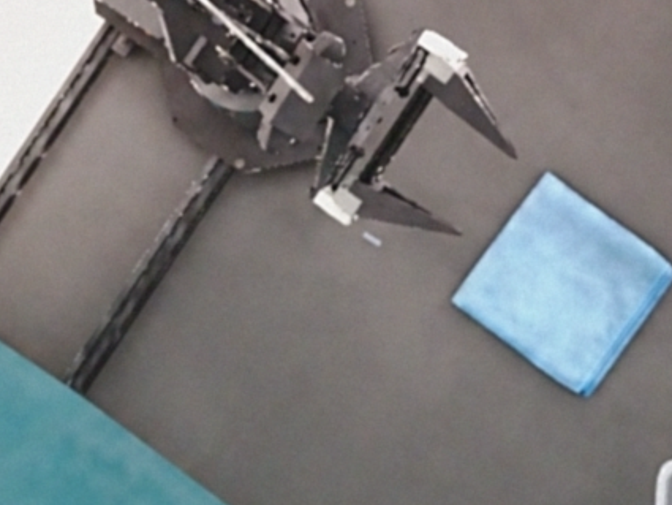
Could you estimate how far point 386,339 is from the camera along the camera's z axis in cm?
121.0

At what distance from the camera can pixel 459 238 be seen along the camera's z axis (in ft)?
3.952

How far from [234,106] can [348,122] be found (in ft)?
0.896

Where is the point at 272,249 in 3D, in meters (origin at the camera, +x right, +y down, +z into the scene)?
(-0.062, -0.003, 1.231)

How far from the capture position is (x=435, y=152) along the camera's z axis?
121.3cm

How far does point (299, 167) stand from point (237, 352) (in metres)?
0.193

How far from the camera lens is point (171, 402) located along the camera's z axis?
1.237m

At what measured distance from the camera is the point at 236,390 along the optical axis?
1229 mm

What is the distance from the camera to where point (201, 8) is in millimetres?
888

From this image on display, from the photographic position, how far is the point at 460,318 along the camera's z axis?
120.0cm

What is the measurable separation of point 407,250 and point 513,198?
11.5 centimetres

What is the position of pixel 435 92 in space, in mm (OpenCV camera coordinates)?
(71, -114, 884)

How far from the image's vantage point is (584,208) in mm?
1180

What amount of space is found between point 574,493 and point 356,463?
8.28 inches
